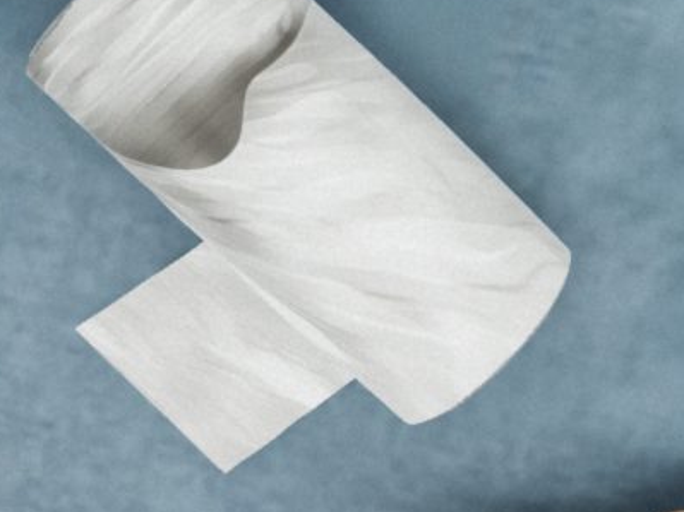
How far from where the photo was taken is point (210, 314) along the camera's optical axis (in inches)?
15.75

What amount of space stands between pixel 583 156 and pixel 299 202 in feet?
0.32

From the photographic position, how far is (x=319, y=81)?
31.9 centimetres

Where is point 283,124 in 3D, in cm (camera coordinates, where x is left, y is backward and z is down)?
(1.4, -31.5, -3.2)

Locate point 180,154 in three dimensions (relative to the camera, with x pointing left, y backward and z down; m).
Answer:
(0.040, -0.319, -0.025)

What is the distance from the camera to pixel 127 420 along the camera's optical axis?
1.369 ft

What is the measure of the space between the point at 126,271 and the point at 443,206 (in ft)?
0.40

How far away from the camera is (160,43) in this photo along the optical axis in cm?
31.0

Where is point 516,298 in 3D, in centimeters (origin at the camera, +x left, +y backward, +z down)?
(-4.5, -32.8, 1.1)

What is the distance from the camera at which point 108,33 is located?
0.31m

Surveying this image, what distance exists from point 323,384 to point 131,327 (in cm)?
6.3

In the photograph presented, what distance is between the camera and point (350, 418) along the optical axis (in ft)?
1.34

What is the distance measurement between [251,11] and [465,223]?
76 mm

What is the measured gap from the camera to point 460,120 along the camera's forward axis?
1.224ft

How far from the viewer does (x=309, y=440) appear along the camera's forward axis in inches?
16.25

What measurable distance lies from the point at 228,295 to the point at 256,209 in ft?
0.27

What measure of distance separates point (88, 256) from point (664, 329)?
0.18 m

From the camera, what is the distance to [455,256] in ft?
1.06
